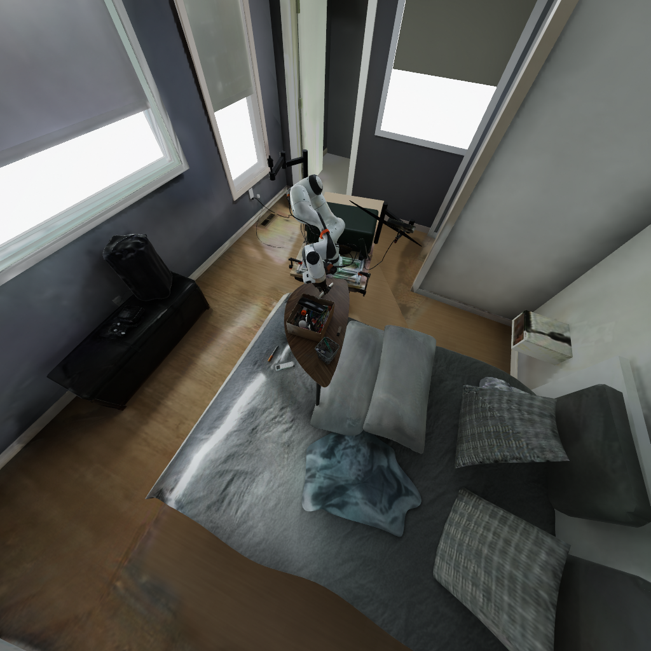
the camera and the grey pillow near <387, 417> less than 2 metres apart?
Yep.
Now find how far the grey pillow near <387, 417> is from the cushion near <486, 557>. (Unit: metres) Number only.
0.71
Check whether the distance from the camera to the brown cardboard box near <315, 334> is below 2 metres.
Yep.
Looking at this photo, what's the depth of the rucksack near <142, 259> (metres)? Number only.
1.79
